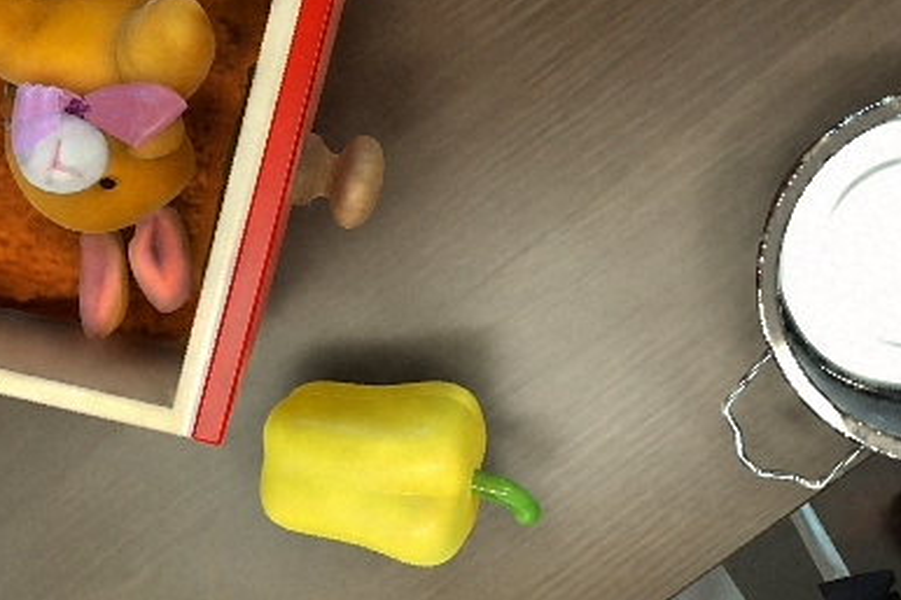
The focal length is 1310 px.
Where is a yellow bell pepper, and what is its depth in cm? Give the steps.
Position in the image: (365, 461)
Opposite edges: (261, 472), (489, 472)
Size in the image = 489 - 261 = 228 px
Actual size ≈ 6.1 cm
Depth = focal length · actual size / size in the image = 1310 · 6.1 / 228 = 35.0 cm
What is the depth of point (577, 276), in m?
0.370
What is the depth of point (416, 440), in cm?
33.6
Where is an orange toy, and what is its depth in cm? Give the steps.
Position in the image: (131, 45)
Opposite edges: (11, 169), (207, 76)
Size in the image = √((207 - 11)² + (169 - 76)²) = 217 px
Actual size ≈ 4.7 cm
Depth = focal length · actual size / size in the image = 1310 · 4.7 / 217 = 28.4 cm
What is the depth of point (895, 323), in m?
0.366
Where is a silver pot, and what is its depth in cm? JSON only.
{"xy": [899, 295], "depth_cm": 36.5}
